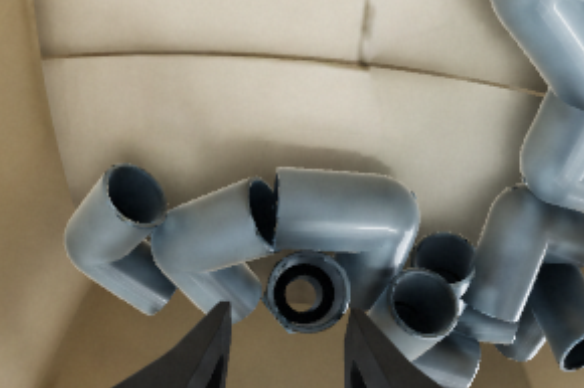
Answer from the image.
[request] tool tip to the gray adapter, distance please
[reply] About 1.1 in from the gray adapter.
[request] Is the arm lined up on point column 125, row 123, give or take 1.4 in?
[reply] No.
[request] What direction, left or right, puts the gripper in line with point column 113, row 220?
[reply] Left, I think.
[request] How far up or down in the gripper frame must the TCP shift to be aligned with point column 113, row 220?
[reply] A correction of 0.9 in up.
[request] How far past the fingertips, in the pointing direction, is point column 113, row 220?
[reply] 0.6 in from the fingertips.
